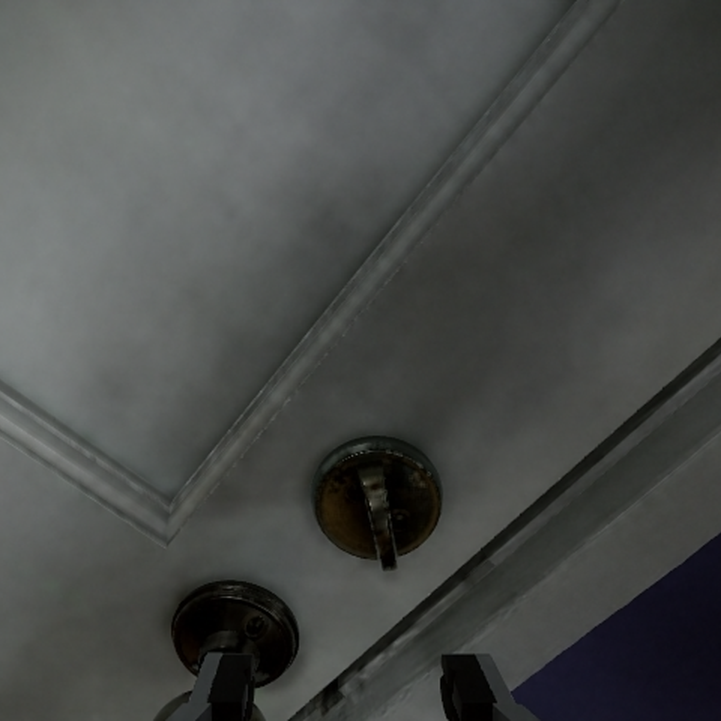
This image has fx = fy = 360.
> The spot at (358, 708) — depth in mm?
195 mm
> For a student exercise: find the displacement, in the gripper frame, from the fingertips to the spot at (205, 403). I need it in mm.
left by 69 mm, up by 71 mm, forward by 76 mm
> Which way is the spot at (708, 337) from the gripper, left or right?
right
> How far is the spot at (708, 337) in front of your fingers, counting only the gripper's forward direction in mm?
44 mm
